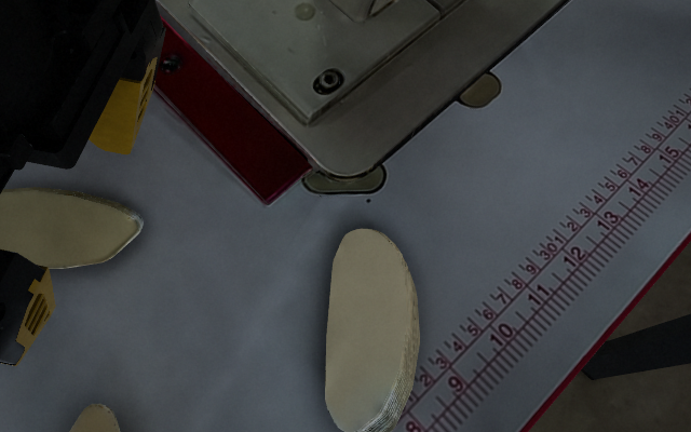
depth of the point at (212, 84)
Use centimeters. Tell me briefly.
Depth: 25.5 cm.
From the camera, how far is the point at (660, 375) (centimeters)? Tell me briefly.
Its depth is about 92.1 cm.
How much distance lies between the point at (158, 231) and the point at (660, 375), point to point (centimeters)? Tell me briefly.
That's roughly 102.0 cm.
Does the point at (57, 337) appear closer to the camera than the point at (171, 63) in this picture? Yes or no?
yes
